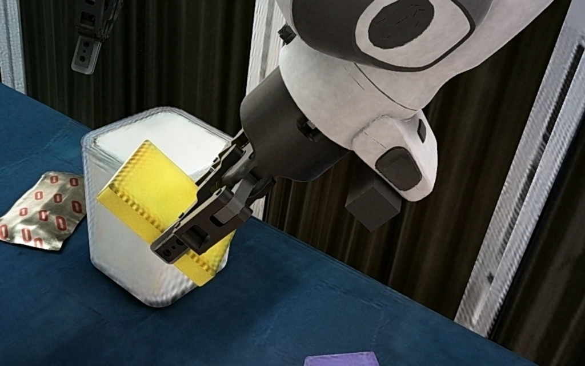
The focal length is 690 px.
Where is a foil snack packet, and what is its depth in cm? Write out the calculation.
Position in the image: (54, 196)
Edge pixels: (13, 204), (85, 214)
Span in pixels = √((85 - 13)² + (214 - 204)²) = 73 px
Physical span ≈ 9.0 cm
Distance = focal length · physical span / span in pixels = 690 · 9.0 / 73 = 85.1 cm
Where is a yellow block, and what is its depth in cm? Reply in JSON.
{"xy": [153, 195], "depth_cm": 51.7}
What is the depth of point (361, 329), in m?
0.80
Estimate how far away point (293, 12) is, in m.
0.32
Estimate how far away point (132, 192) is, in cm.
50.3
